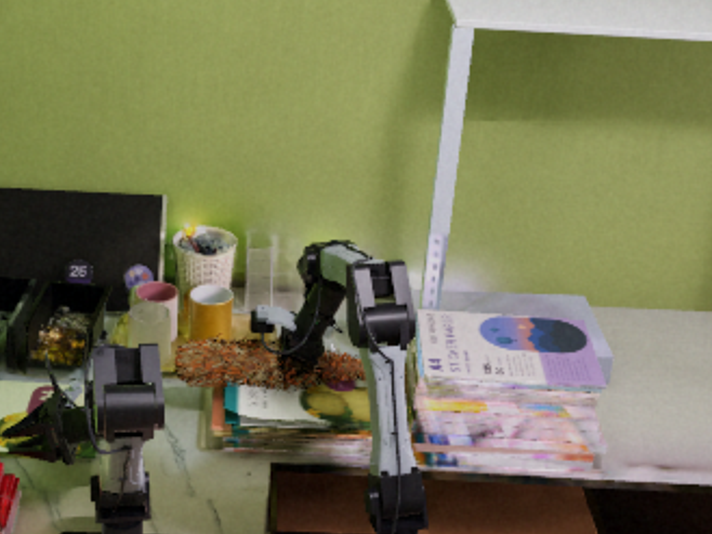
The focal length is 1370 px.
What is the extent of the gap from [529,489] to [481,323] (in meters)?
0.425

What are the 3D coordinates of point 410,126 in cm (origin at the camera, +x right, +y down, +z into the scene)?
(10.9, -28.4, 275.2)

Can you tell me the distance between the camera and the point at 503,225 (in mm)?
2864

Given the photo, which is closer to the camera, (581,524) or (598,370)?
(598,370)

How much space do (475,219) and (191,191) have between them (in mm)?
591

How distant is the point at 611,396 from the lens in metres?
2.637

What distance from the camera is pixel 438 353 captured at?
7.841 ft

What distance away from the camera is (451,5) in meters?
2.391

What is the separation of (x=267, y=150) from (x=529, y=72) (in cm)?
54.6

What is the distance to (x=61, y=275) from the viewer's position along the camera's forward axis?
2764mm

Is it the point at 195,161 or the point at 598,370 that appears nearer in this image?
the point at 598,370

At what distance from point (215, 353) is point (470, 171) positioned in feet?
2.382

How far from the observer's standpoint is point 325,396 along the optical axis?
2.419 meters

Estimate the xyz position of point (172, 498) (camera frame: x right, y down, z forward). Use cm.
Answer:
(-30.2, 38.0, 223.9)

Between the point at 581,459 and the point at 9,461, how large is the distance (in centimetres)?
97.8

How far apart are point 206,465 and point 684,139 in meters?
1.196

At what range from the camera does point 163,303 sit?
103.19 inches

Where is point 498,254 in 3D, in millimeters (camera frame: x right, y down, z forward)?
(301, -28, 2894)

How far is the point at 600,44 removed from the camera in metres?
2.694

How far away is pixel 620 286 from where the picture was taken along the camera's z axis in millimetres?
2944
